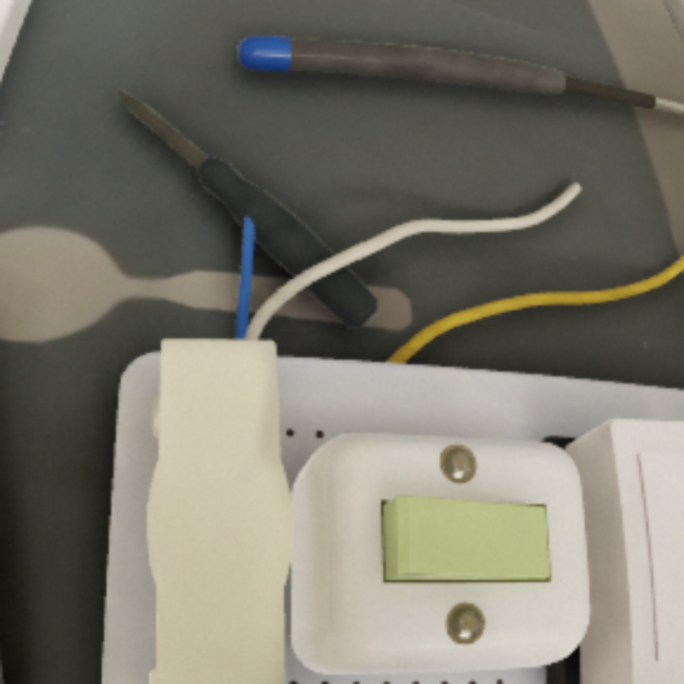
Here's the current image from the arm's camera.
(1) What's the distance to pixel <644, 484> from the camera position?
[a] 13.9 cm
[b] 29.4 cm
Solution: a
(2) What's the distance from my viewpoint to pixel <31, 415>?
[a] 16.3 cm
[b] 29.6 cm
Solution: a
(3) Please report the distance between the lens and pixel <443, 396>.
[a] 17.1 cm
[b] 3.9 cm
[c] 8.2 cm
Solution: a
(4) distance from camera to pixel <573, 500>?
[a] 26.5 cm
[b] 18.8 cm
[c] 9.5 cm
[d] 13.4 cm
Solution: d
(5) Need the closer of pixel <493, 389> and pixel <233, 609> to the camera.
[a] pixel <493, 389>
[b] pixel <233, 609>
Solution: b
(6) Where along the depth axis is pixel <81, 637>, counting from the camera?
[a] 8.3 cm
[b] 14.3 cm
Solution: b
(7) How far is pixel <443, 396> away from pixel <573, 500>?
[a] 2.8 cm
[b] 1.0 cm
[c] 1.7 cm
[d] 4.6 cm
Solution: d
